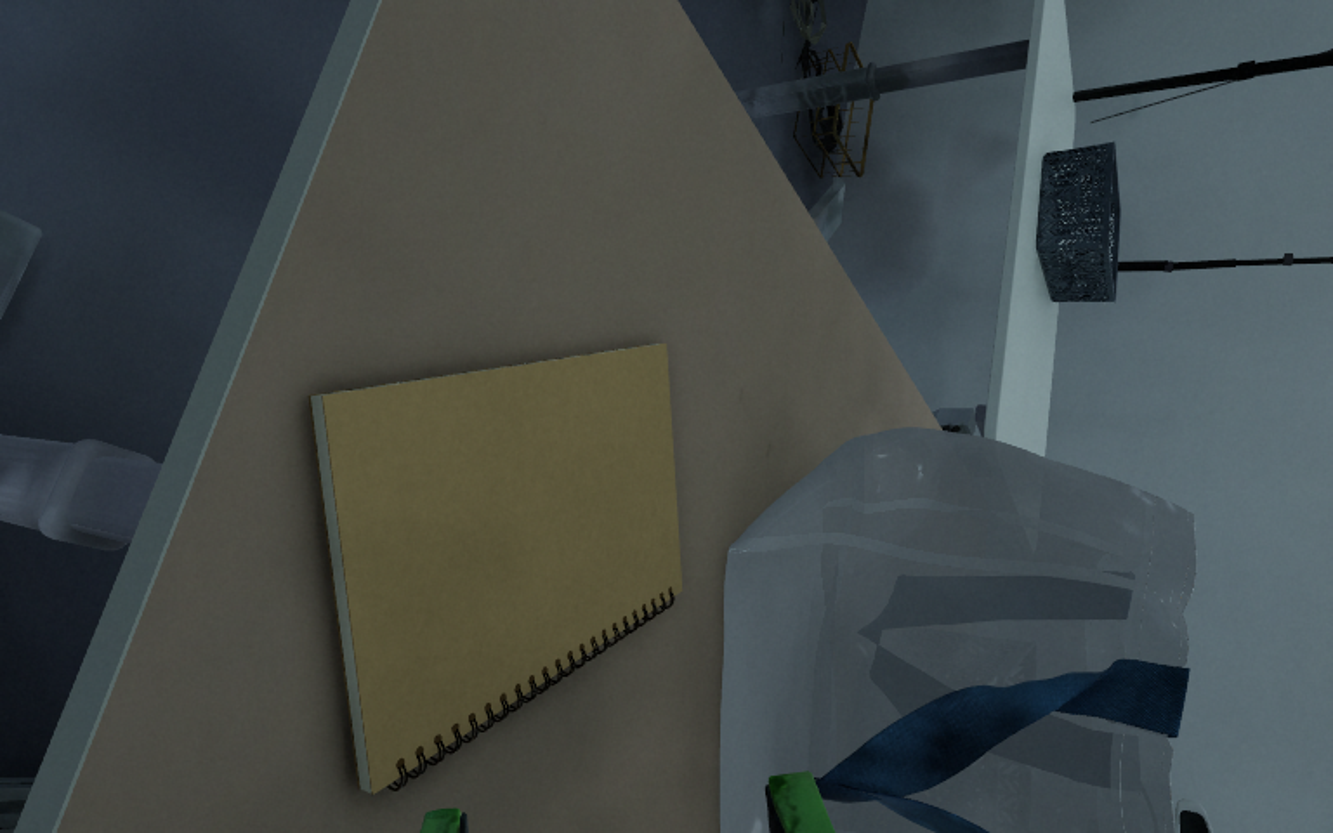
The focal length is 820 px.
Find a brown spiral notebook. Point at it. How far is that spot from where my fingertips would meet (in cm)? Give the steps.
Where the fingertips would meet: pixel (622, 829), depth ≈ 15.1 cm
Brown spiral notebook: pixel (535, 519), depth ≈ 34.6 cm
Forward = object depth − fingertip depth = 34.6 − 15.1 = 19.5 cm
Right of the fingertips ≈ -4.7 cm
Down from the fingertips ≈ -3.3 cm
Distance = √(forward² + right² + down²) = √(19.5² + (-4.7)² + (-3.3)²) = 20.3 cm
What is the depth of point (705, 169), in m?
0.480
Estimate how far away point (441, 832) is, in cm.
13.8
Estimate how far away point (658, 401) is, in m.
0.427
